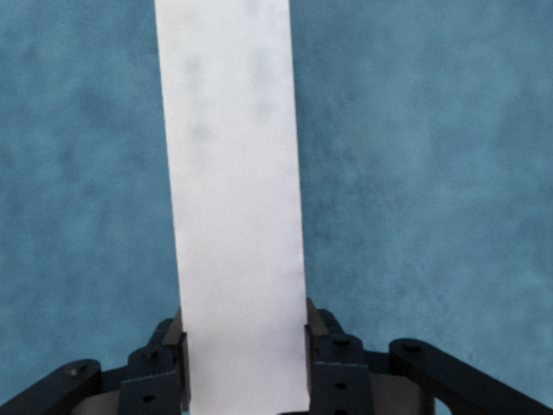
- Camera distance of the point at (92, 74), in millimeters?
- 209 millimeters
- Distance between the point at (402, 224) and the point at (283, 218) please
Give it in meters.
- 0.127 meters
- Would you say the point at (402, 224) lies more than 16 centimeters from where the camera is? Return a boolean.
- true
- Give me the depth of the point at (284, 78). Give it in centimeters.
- 12.0 centimeters
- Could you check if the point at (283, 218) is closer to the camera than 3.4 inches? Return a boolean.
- false
